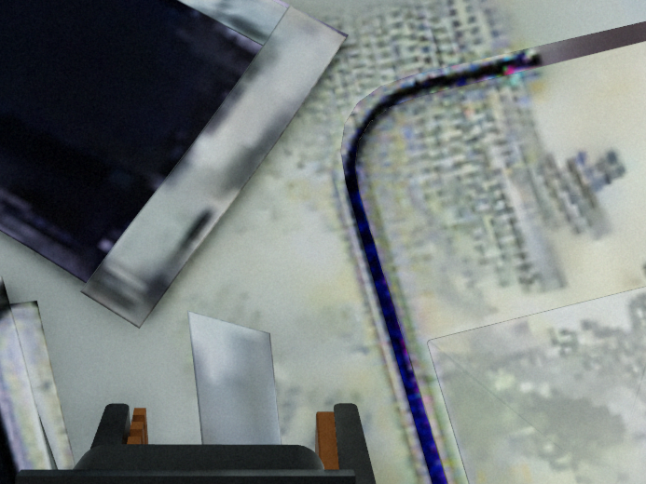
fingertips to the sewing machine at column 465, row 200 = 5 centimetres to the right / 3 centimetres up / 5 centimetres forward
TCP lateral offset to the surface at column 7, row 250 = 5 centimetres to the left
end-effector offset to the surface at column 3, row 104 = 5 centimetres to the left / 4 centimetres up / 6 centimetres forward
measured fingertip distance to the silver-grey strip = 2 centimetres
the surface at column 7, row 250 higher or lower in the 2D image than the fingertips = higher
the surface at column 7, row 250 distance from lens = 20 centimetres
